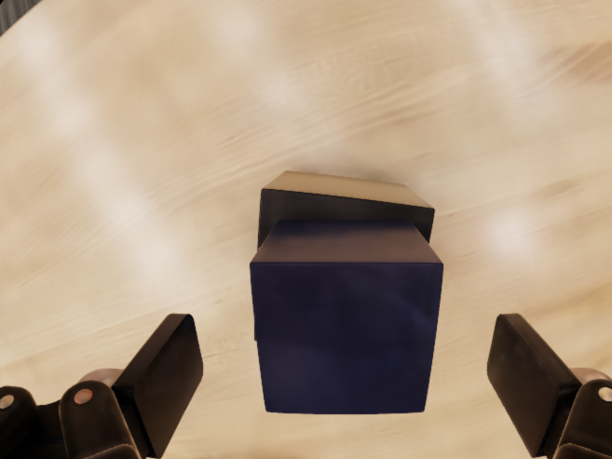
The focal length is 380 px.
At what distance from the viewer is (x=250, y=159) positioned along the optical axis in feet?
0.68

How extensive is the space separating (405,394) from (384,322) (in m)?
0.03

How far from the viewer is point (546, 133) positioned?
18.8 centimetres

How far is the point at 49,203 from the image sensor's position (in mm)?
225

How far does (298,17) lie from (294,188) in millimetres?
106

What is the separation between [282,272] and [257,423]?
0.680 ft

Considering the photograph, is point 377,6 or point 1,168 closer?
point 377,6

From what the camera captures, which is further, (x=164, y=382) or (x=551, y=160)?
(x=551, y=160)

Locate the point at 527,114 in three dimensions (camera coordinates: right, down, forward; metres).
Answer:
(0.123, -0.068, 0.186)

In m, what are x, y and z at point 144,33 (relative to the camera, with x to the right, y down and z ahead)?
(-0.096, -0.117, 0.194)

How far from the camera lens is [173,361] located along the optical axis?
0.09 m

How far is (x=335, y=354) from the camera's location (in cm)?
10.0

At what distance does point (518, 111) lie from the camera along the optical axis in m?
0.19

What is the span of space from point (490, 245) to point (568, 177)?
0.218ft

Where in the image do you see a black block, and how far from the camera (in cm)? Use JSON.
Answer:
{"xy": [279, 192], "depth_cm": 14.2}

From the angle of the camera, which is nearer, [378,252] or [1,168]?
[378,252]

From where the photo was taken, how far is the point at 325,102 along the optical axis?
19.7cm

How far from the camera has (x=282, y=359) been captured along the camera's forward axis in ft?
0.34

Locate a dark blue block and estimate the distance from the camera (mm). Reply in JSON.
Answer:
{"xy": [325, 303], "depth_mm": 97}
